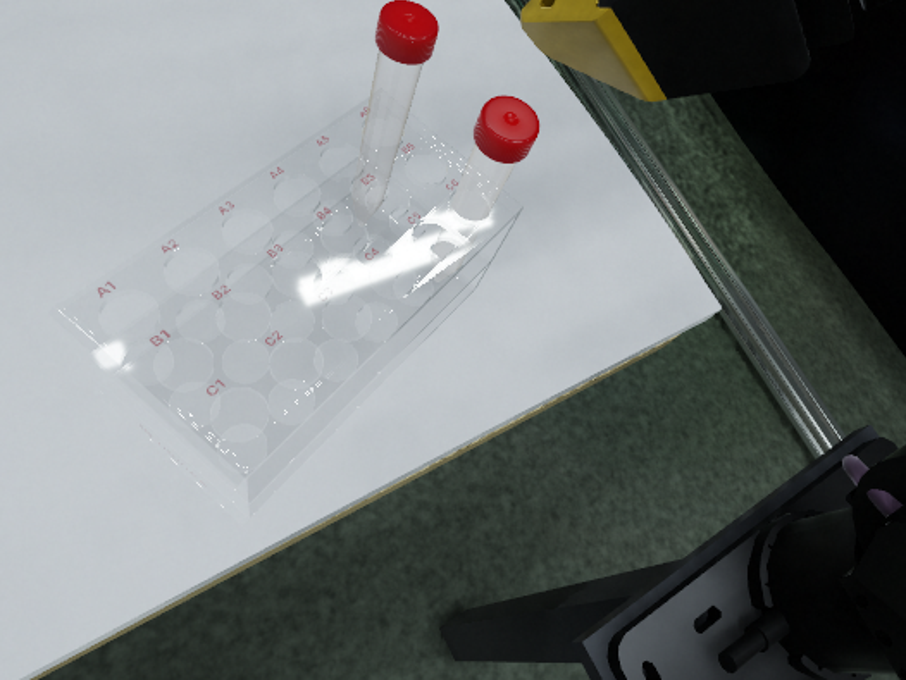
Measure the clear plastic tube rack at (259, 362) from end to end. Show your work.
Real size ≈ 15.7 cm
Edges: (136, 429), (429, 129)
Size in the image = √((429 - 136)² + (429 - 129)²) = 419 px
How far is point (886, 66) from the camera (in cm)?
99.4
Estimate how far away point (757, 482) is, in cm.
105.4
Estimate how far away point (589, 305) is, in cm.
35.4
